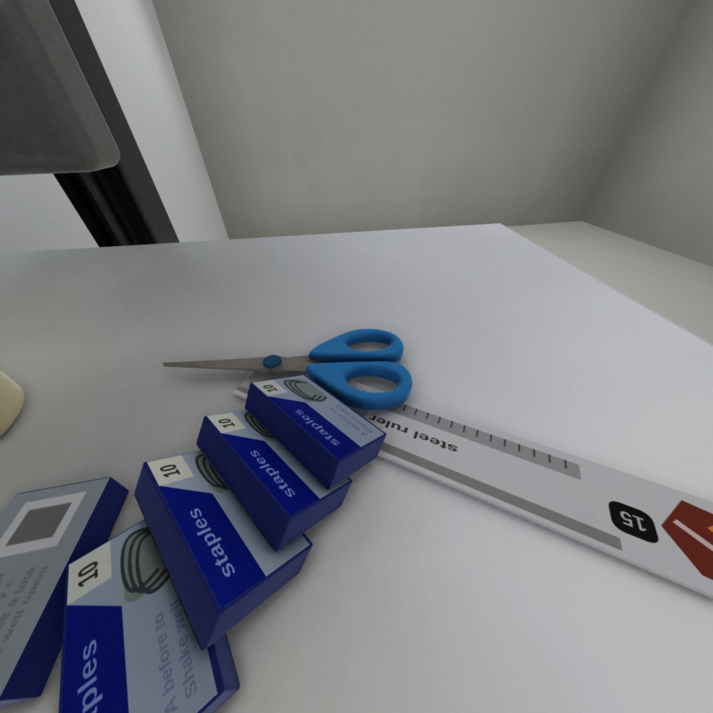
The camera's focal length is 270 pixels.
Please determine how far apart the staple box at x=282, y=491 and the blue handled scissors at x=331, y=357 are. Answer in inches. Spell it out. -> Three inches
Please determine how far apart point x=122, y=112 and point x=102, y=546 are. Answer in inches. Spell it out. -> Twenty-seven inches
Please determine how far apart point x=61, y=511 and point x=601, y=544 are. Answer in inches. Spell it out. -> Seven inches
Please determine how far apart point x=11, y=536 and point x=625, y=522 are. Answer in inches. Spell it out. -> Eight inches
